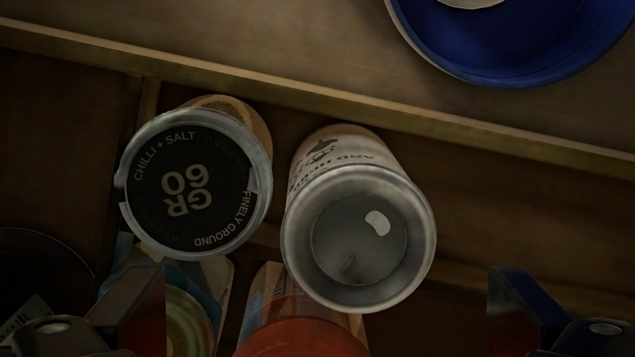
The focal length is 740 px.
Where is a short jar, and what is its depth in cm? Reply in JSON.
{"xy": [182, 203], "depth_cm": 25.9}
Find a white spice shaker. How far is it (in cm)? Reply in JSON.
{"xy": [359, 263], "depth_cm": 24.3}
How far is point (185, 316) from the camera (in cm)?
27.6
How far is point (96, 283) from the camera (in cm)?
30.9
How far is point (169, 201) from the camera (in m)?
0.26
